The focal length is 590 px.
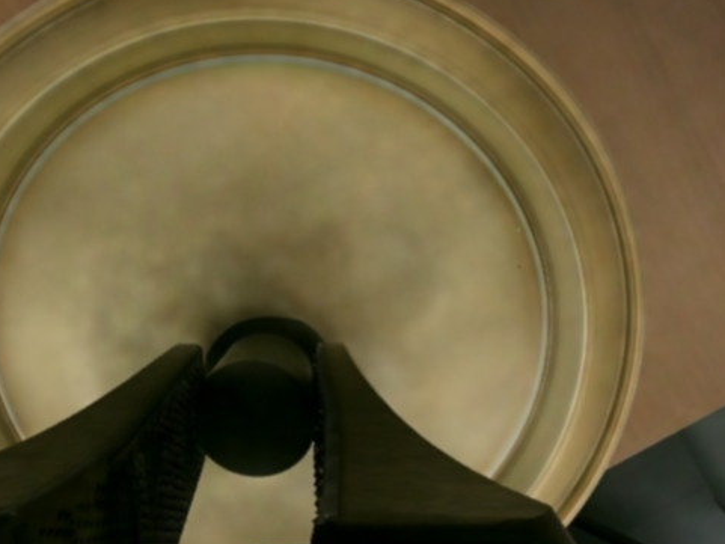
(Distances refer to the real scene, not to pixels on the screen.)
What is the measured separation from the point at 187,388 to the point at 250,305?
0.090 feet

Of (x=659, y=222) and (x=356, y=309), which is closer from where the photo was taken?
(x=356, y=309)

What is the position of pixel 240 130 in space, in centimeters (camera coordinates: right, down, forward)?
(-2.5, -2.9, 11.9)

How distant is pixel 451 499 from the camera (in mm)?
57

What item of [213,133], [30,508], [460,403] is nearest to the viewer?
[30,508]

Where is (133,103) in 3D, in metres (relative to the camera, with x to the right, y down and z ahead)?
(-0.047, -0.035, 0.119)

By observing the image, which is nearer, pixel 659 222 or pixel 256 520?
pixel 256 520

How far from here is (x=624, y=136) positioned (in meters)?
0.23

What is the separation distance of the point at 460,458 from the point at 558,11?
16.7cm

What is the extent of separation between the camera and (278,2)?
11.0 centimetres

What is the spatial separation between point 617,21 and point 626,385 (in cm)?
15.0

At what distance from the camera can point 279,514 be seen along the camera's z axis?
0.466 ft

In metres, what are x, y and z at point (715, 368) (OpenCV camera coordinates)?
(0.151, 0.042, 0.262)

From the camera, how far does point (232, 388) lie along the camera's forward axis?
0.10 meters

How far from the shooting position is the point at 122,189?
0.393ft

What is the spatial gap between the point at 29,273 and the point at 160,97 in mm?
48

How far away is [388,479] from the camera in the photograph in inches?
2.46

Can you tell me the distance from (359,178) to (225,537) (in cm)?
9.5

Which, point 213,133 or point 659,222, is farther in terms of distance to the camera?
point 659,222

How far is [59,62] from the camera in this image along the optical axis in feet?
0.36

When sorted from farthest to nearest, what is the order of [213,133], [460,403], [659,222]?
[659,222] > [460,403] > [213,133]

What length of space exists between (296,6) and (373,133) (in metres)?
0.03

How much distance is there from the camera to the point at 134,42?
0.11 meters
